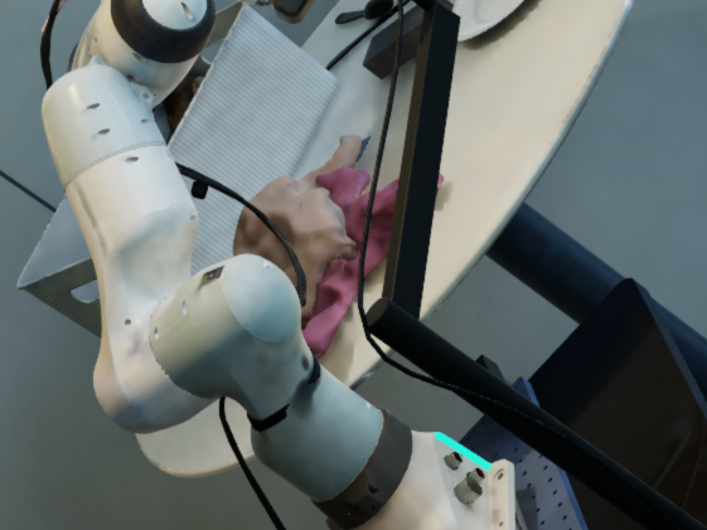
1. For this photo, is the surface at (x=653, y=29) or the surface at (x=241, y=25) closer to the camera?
The surface at (x=241, y=25)
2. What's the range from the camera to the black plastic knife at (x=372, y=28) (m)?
3.19 m
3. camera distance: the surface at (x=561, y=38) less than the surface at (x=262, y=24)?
Yes
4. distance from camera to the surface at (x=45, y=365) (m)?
3.87 m
